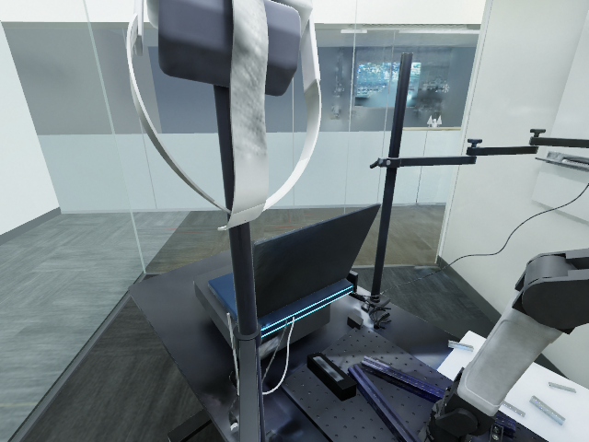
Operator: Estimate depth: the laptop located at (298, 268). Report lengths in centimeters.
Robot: It's 67.7 centimeters away.
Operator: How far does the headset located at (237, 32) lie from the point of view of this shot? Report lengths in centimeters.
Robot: Its depth is about 22.5 centimeters.
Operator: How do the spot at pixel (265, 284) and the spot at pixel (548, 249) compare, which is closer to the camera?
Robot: The spot at pixel (265, 284), I think.
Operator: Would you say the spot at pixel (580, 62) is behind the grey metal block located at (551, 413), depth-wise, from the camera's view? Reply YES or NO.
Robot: YES
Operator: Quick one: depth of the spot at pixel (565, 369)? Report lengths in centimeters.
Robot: I'd estimate 147.4 centimeters.
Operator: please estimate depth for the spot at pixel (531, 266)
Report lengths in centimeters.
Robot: Around 40.8 centimeters.
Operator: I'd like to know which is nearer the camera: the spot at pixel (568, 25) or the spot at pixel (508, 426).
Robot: I'd say the spot at pixel (508, 426).
